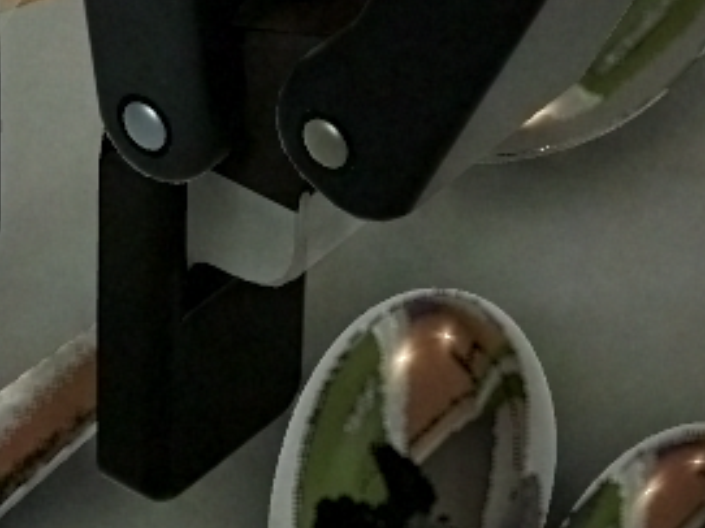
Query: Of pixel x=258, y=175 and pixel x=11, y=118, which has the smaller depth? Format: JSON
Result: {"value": "pixel x=258, y=175"}
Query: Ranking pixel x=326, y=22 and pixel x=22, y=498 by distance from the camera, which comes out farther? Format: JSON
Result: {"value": "pixel x=22, y=498"}
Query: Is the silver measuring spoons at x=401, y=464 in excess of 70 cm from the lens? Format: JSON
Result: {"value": false}
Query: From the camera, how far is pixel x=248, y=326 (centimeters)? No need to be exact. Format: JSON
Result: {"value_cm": 44}
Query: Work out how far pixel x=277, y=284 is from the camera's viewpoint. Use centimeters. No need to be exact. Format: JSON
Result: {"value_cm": 42}
